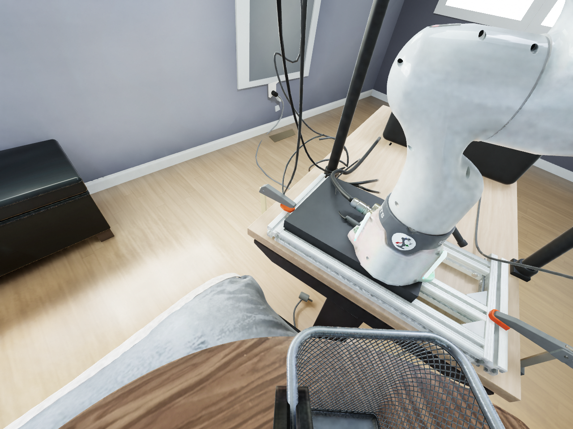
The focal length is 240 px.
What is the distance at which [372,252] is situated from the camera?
1.542ft

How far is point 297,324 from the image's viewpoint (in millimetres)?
1186

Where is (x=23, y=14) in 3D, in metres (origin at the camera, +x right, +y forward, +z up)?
(-1.096, 1.013, 0.836)

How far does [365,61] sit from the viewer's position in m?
0.547

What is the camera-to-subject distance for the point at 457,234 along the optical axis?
24.51 inches

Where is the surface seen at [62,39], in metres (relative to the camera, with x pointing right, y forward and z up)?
(-1.041, 1.130, 0.815)

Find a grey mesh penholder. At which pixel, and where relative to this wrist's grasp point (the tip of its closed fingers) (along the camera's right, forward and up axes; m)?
(359, 421), offset (0.054, 0.071, -0.068)

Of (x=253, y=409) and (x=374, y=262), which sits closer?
(x=253, y=409)

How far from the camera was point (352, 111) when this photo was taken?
631 millimetres

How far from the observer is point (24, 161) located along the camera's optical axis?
111.9 cm

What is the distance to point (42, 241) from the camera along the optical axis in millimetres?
1144

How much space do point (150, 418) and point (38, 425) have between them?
24.86 inches

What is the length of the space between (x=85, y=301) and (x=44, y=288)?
220 mm

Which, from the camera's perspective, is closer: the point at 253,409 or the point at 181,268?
the point at 253,409

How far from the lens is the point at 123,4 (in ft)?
3.952

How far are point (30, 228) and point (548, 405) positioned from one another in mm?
2422

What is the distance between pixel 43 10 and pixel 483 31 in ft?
5.347

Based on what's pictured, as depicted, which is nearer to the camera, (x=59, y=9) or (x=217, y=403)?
(x=217, y=403)
